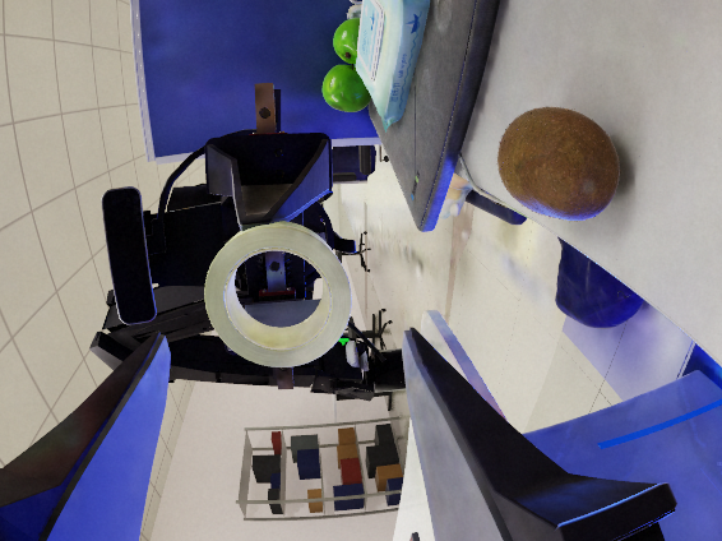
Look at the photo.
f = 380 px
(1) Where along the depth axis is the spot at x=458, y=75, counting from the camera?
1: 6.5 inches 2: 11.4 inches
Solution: 2
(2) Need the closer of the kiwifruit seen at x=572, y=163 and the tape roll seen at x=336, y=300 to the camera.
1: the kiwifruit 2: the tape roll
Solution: 2
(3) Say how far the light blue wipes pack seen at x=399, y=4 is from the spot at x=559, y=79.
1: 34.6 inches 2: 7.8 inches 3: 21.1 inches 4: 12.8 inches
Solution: 2
